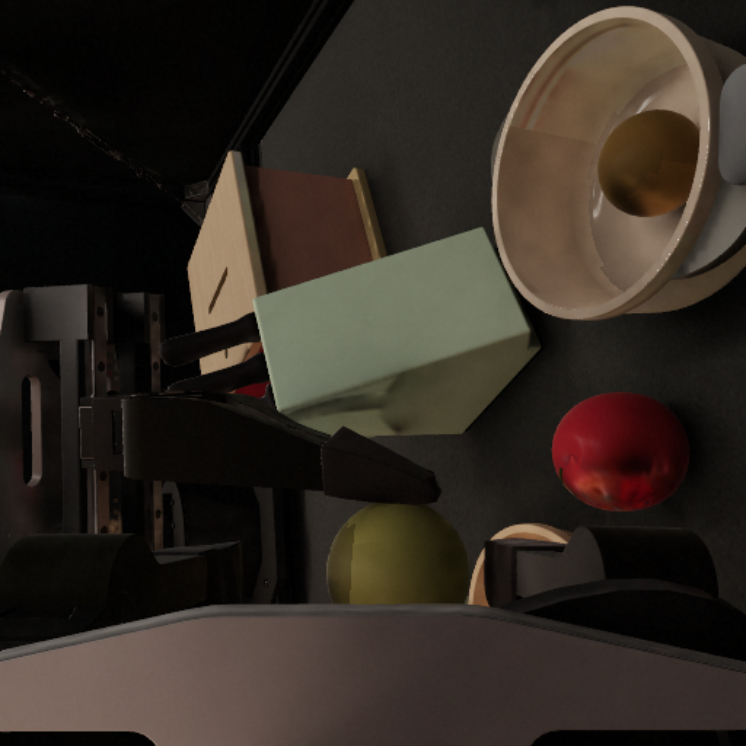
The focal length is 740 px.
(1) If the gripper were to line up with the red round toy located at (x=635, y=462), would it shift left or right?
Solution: right
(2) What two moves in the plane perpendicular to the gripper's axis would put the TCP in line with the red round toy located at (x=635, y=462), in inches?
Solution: 4.1 in to the right, 0.6 in up
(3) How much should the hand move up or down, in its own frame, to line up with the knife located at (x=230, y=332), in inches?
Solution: 2.7 in up
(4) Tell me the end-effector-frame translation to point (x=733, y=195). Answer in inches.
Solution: 4.7 in to the right, 4.2 in up, 1.8 in forward
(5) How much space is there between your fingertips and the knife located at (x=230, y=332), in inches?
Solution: approximately 9.4 in
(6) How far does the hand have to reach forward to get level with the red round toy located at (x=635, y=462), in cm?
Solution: approximately 9.4 cm
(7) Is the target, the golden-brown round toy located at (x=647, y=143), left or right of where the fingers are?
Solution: right
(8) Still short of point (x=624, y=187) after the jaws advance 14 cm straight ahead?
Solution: nope
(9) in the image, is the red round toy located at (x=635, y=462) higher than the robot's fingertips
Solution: yep
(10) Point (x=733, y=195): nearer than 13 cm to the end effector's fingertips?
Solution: nope
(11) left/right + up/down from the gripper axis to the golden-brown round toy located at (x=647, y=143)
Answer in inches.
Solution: 4.2 in to the right, 5.4 in up
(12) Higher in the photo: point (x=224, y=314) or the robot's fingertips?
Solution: point (x=224, y=314)
